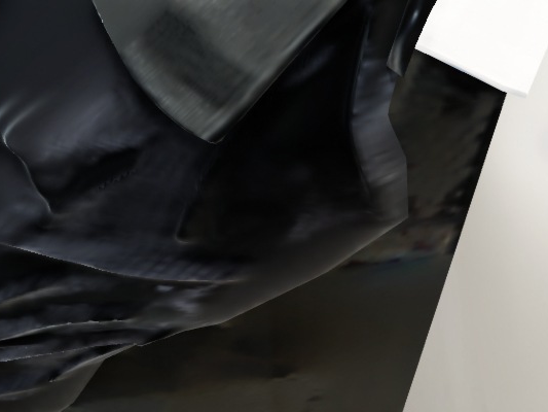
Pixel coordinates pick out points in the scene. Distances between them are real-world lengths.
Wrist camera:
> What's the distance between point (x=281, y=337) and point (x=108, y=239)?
Around 20.7 centimeters, point to point.
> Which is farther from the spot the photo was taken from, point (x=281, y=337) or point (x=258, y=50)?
Point (x=281, y=337), it's more distant.
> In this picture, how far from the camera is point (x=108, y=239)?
It's 29.5 centimeters away.
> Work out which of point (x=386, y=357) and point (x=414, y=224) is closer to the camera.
I'd say point (x=414, y=224).
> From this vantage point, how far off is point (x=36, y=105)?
It's about 27.4 centimeters away.
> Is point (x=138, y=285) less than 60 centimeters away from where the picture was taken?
Yes
